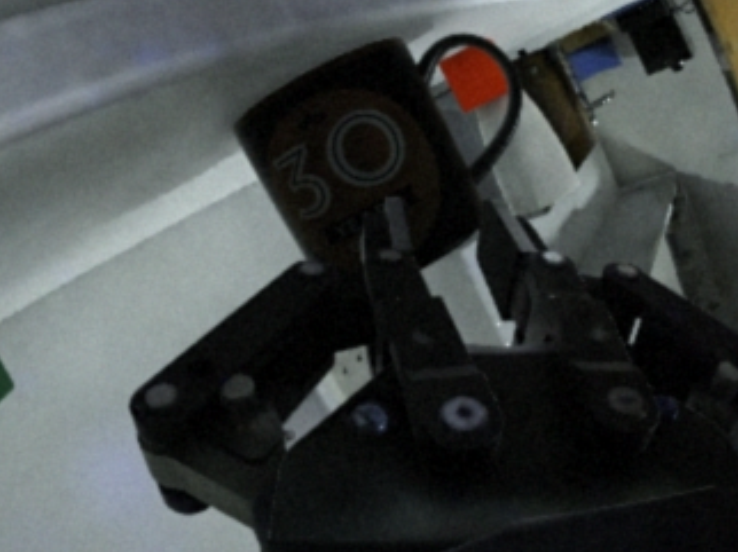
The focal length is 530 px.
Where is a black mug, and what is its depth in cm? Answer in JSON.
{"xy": [386, 143], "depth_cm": 20.2}
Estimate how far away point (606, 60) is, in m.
1.750
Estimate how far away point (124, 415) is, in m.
0.605
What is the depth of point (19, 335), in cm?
54.2
